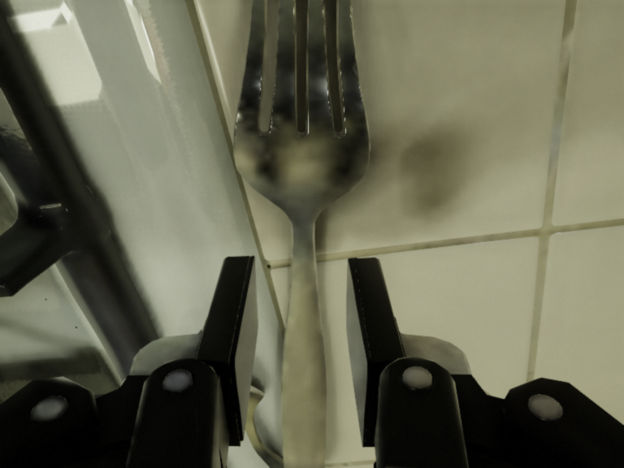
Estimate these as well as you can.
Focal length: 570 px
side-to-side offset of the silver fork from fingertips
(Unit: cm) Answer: To line the gripper up with the silver fork, it needs to move 0.2 centimeters left.
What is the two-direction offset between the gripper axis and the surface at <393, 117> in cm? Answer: Getting the TCP in line with the surface at <393, 117> takes 2.2 centimeters right and 3.5 centimeters up.
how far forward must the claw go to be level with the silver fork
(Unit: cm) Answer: In the pointing direction, the distance still to close between the jaws and the silver fork is 0.6 centimeters.
